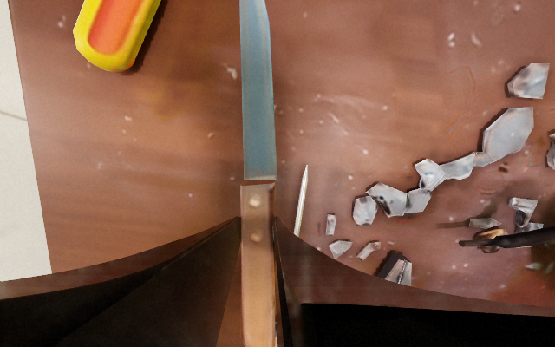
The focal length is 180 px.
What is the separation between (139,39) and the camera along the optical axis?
121 millimetres

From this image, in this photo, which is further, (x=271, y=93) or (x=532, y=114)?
(x=532, y=114)

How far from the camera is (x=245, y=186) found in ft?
0.325

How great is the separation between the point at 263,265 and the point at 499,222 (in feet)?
0.653

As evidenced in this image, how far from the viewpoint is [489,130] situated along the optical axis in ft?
0.438

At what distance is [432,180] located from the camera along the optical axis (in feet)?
0.458

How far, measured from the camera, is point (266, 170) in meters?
0.102

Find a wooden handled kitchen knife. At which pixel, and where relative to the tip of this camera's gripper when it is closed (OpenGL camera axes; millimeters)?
[251, 49], offset (-1, 93, 12)

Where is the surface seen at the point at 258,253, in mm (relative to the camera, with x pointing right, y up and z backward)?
(-11, -46, -104)

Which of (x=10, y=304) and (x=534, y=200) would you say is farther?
(x=534, y=200)

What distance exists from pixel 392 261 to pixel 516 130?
0.436 feet

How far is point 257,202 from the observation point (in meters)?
0.100

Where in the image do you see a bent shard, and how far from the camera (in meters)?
(529, 205), 0.143 meters

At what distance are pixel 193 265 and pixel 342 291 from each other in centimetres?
4.3

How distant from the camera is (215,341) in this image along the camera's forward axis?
6.8cm

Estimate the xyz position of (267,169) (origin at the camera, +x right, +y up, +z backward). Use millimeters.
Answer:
(-6, 2, -102)

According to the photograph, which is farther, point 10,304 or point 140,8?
point 140,8

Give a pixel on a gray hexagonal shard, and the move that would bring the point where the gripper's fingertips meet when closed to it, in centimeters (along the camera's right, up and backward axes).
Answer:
[513,133], offset (18.6, 5.8, -2.6)

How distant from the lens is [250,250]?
10.4cm

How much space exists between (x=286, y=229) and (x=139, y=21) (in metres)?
0.157
